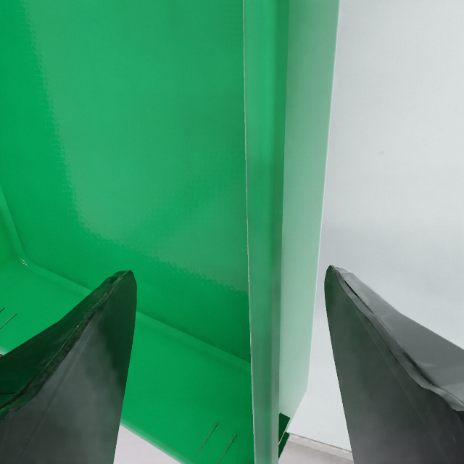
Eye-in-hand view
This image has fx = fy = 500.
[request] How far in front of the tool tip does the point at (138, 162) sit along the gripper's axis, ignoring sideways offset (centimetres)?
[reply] Roughly 9.6 cm.
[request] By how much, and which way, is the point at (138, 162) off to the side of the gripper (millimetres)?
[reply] Probably 43 mm to the left.
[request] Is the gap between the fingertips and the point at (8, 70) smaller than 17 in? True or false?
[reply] True.
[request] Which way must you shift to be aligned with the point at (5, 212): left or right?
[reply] Left, that's it.
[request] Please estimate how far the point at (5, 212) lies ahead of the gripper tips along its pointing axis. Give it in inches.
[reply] Looks like 5.5 in.
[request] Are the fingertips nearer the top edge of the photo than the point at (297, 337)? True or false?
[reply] True.
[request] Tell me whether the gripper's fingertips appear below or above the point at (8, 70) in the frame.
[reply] The gripper's fingertips appear below the point at (8, 70) in the frame.
